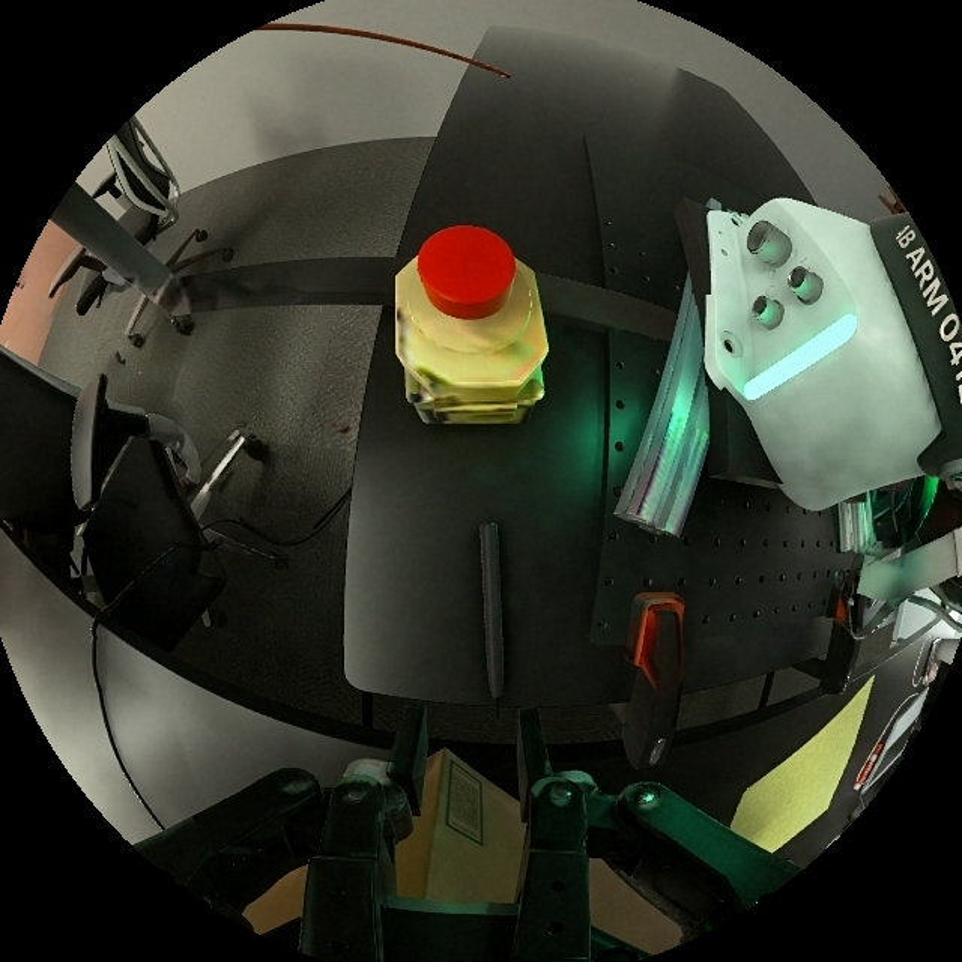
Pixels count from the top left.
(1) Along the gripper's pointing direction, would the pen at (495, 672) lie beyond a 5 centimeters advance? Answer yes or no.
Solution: yes
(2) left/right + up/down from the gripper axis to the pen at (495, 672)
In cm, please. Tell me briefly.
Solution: Move 0.9 centimeters to the right and 2.1 centimeters down.
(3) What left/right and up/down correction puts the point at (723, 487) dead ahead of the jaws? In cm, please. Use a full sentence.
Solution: Move the gripper 15.8 centimeters to the right and 8.1 centimeters up.
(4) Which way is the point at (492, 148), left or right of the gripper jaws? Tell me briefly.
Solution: Hmm, right.
